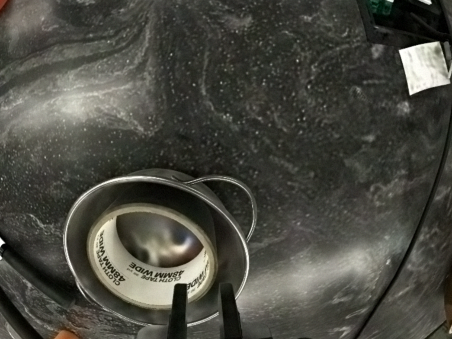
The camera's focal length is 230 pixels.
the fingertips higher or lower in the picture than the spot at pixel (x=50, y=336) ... higher
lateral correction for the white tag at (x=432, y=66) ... right
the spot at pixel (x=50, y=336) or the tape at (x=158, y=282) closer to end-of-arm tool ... the tape
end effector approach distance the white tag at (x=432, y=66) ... 0.06 m
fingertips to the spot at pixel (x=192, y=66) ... left 0.01 m, up 0.13 m, forward 0.08 m
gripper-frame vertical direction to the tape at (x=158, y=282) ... down
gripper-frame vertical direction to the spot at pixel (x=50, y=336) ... down
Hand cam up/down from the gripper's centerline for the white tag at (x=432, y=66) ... up
